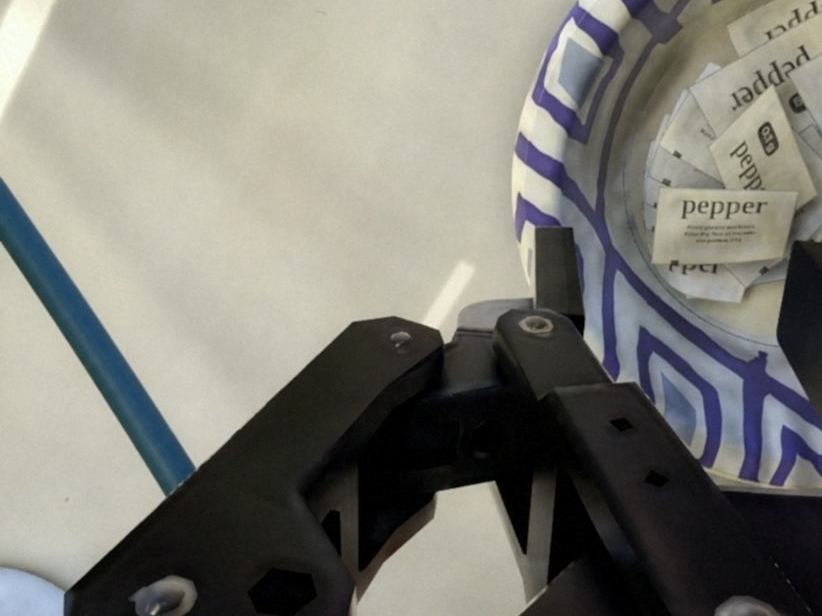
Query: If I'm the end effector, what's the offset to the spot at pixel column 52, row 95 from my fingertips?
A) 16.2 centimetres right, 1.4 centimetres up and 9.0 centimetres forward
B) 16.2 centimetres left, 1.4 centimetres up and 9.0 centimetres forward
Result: B
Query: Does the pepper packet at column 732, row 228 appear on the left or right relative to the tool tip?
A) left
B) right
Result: B
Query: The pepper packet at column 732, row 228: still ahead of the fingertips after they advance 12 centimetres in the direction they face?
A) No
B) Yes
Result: A
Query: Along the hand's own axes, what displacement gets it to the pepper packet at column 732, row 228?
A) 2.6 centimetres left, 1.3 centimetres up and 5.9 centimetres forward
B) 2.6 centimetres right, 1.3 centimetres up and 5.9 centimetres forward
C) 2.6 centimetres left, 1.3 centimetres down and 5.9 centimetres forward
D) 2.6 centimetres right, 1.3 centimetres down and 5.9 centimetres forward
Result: D
